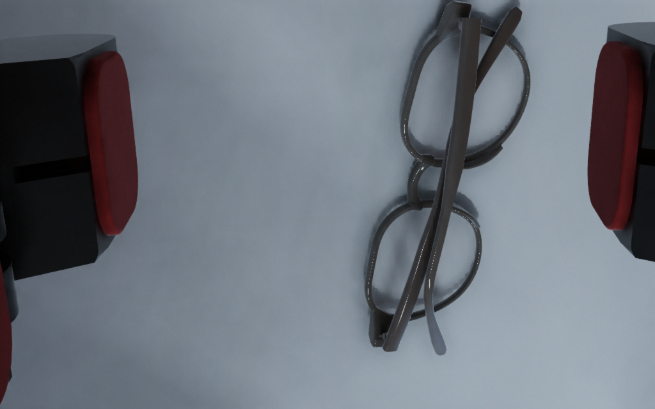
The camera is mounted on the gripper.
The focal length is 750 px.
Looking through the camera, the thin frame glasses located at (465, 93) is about 25.9 centimeters away.
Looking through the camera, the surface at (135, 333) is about 30.1 centimeters away.
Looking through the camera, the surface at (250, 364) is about 32.3 centimeters away.
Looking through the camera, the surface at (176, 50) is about 25.6 centimeters away.
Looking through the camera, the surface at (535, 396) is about 37.7 centimeters away.
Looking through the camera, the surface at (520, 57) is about 28.5 centimeters away.
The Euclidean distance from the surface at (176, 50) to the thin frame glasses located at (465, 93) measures 10.0 centimeters.
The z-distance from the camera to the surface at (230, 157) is 27.8 centimeters.
